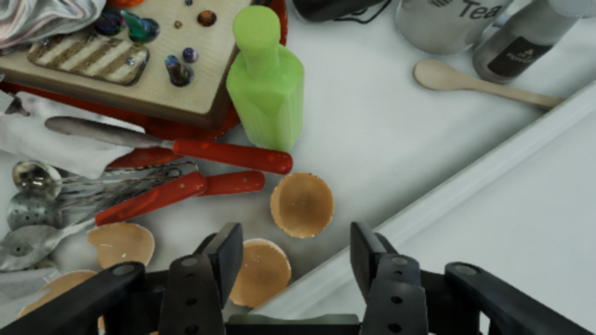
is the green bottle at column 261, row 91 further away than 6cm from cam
yes
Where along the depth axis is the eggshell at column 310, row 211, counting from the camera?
21.6cm
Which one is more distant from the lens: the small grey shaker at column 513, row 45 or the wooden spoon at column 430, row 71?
the wooden spoon
